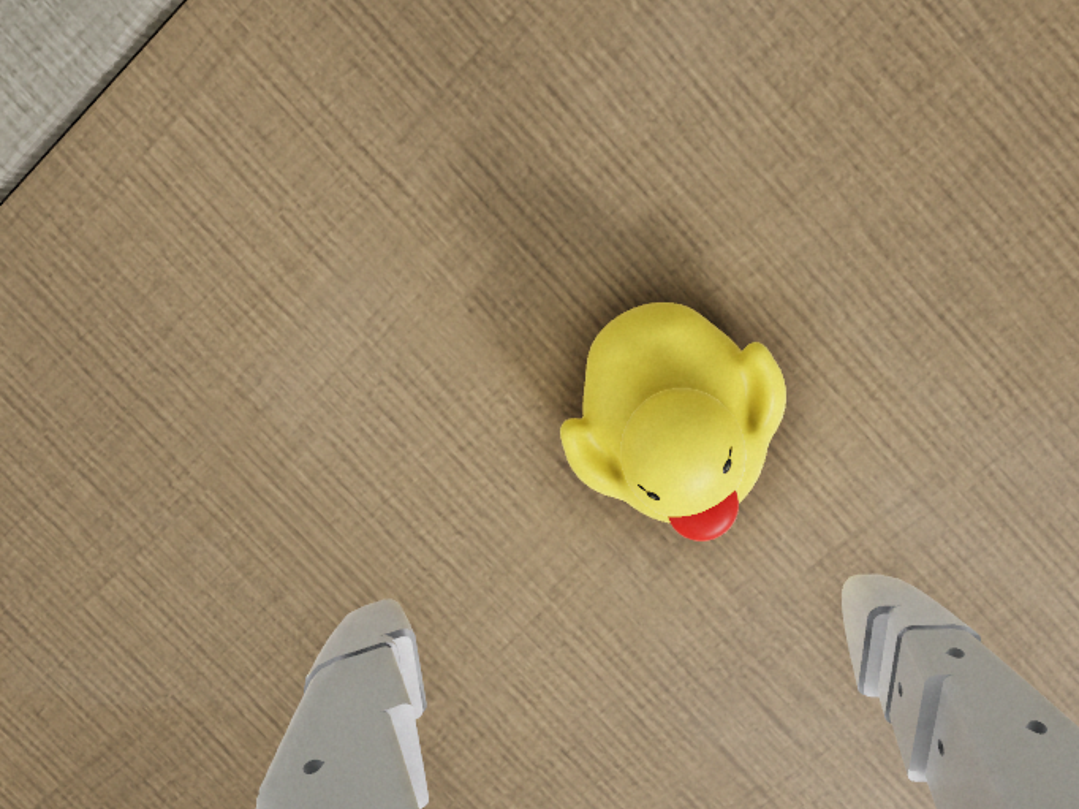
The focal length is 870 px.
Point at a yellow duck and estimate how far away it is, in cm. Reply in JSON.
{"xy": [687, 467], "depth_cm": 11.3}
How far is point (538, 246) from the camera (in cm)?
13.8
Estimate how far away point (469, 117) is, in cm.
13.6
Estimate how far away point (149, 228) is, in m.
0.142
